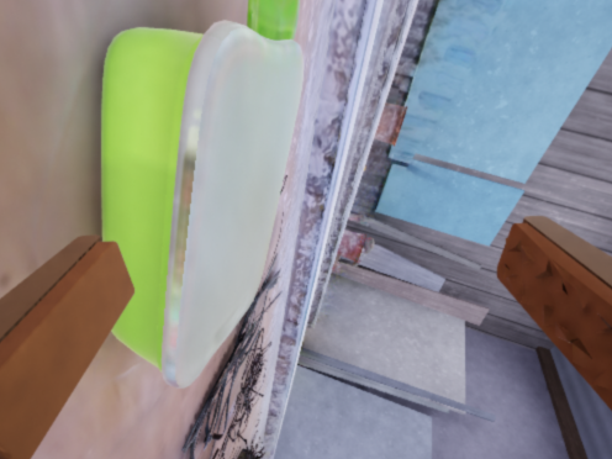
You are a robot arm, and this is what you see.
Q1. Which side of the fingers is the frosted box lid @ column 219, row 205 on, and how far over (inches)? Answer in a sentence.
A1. The sideways correction needed to align the end effector with the frosted box lid @ column 219, row 205 is 1.3 in to the left.

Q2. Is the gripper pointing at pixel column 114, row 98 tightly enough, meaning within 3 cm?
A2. Nope.

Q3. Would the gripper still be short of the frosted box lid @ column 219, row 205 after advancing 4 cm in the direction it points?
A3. Yep.

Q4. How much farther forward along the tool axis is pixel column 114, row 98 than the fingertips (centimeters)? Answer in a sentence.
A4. In the pointing direction, the distance still to close between the jaws and pixel column 114, row 98 is 8.7 cm.

